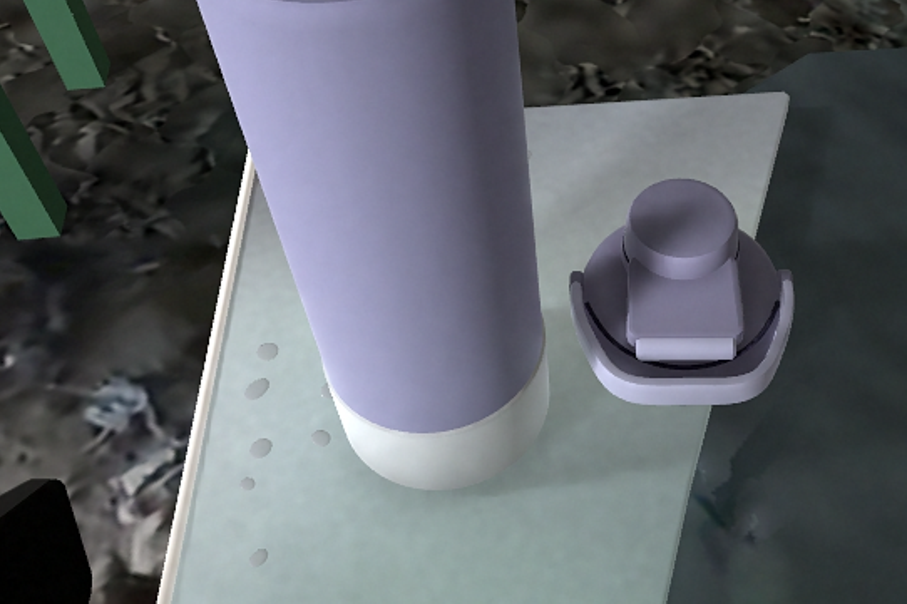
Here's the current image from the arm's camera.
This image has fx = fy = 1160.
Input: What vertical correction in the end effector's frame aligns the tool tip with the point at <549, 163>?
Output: Down 12.7 cm
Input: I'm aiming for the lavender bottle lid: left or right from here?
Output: right
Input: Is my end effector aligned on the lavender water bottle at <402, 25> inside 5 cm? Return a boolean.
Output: True
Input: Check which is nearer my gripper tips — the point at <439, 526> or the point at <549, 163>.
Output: point at <439, 526>
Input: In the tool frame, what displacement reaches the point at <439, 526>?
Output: Left 5.0 cm; down 18.1 cm; forward 18.7 cm
